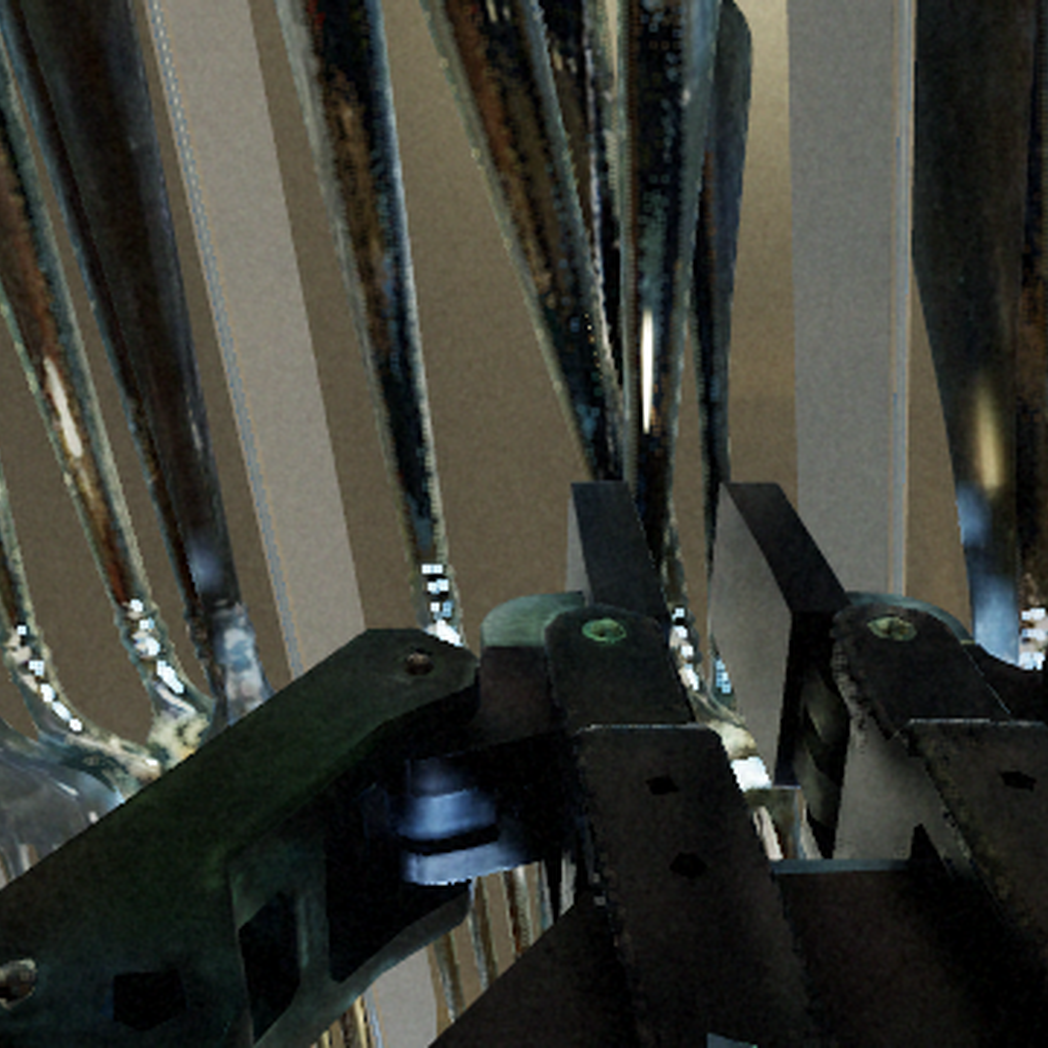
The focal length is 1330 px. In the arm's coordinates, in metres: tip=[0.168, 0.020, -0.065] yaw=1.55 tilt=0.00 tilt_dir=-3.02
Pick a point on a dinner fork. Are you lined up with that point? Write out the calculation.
Dinner fork: pixel (10, 208)
Going straight down, the gripper lands at: (663, 532)
Gap right in the image ≈ -0.085 m
Gap up in the image ≈ 0.041 m
Image right, in the arm's axes = (cos(yaw), sin(yaw)) = (cos(1.55), sin(1.55)) = (0.021, 1.000)
Image up, in the arm's axes = (-sin(yaw), cos(yaw)) = (-1.000, 0.021)
Move = gap right × image right + gap up × image up = -0.085 × (0.021, 1.000) + 0.041 × (-1.000, 0.021) = (-0.043, -0.084) m
New position = tip + move = (0.168, 0.020) + (-0.043, -0.084) = (0.125, -0.064) m
Length of the move = √((-0.043)² + (-0.084)²) = 0.094 m
Lined up (within 0.02 m)? 0.094 ≥ 0.02, so no
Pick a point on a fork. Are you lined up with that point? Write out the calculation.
Fork: pixel (671, 42)
Going straight down, the gripper lands at: (663, 532)
Gap right in the image ≈ -0.001 m
Gap up in the image ≈ 0.060 m
Image right, in the arm's axes = (cos(yaw), sin(yaw)) = (cos(1.55), sin(1.55)) = (0.021, 1.000)
Image up, in the arm's axes = (-sin(yaw), cos(yaw)) = (-1.000, 0.021)
Move = gap right × image right + gap up × image up = -0.001 × (0.021, 1.000) + 0.060 × (-1.000, 0.021) = (-0.060, 0.000) m
New position = tip + move = (0.168, 0.020) + (-0.060, 0.000) = (0.108, 0.020) m
Length of the move = √((-0.060)² + 0.000²) = 0.060 m
Lined up (within 0.02 m)? 0.060 ≥ 0.02, so no
